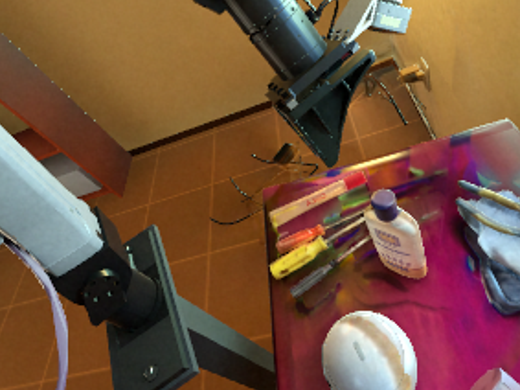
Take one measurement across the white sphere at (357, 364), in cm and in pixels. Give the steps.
Physical span ≈ 10.1 cm
Opposite edges: (322, 364), (417, 364)
Apparent span = 417 − 322 = 95 px
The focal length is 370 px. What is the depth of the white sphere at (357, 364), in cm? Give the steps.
Depth = focal length × physical span ÷ apparent span = 370 × 10.1 ÷ 95 = 39.3 cm
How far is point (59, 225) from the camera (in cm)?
32.8
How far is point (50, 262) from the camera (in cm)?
33.6
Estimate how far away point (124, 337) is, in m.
0.442
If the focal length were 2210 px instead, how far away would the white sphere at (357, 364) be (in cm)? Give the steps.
Depth = focal length × physical span ÷ apparent span = 2210 × 10.1 ÷ 95 = 235.0 cm
